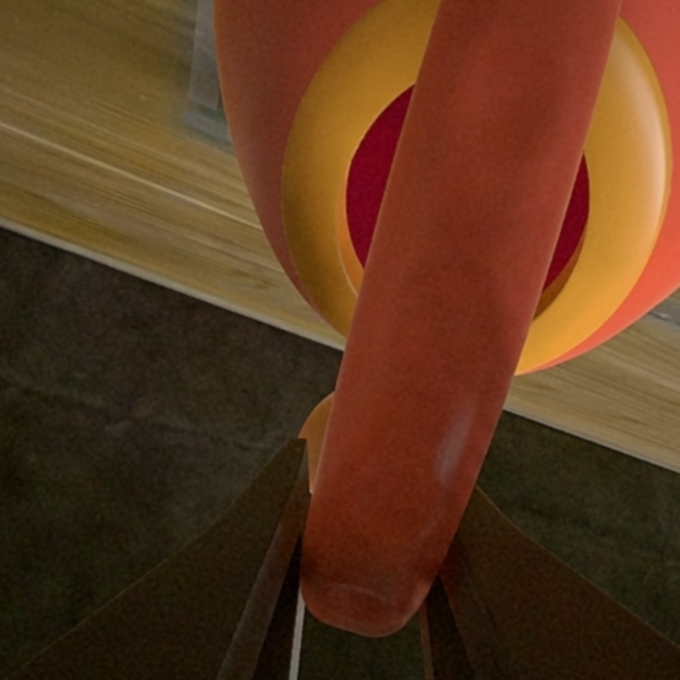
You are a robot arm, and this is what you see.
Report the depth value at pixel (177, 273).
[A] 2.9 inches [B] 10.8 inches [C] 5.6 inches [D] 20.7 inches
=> [D] 20.7 inches
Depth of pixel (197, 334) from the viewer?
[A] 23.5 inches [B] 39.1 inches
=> [A] 23.5 inches
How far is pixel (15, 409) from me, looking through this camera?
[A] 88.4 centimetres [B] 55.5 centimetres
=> [B] 55.5 centimetres
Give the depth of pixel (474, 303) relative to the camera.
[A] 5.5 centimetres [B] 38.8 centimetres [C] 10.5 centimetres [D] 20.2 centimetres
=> [A] 5.5 centimetres
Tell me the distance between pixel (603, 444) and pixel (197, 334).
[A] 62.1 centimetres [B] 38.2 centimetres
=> [B] 38.2 centimetres
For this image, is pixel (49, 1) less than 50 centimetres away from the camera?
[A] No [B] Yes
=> [B] Yes
